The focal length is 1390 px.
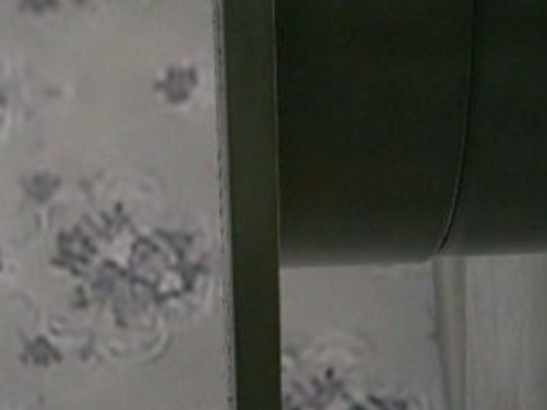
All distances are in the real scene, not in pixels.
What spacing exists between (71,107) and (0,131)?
2.4 cm

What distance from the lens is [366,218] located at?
156 mm

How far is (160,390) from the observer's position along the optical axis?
0.44 meters

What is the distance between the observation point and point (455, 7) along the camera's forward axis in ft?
0.46

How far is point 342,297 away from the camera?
0.44 metres

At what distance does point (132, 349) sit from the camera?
0.44 meters

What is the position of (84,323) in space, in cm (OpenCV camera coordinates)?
(-6.0, 3.7, 43.9)

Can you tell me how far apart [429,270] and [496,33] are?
0.31 metres

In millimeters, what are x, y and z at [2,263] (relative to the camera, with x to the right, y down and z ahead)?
(-87, 19, 442)

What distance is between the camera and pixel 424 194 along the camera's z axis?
15.3 cm

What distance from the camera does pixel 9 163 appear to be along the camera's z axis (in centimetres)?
44.8

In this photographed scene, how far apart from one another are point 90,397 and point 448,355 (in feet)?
0.37

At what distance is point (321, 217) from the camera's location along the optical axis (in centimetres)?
15.5

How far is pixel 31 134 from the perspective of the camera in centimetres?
45.0

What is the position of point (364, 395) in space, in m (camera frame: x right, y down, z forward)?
(0.028, 0.060, 0.437)
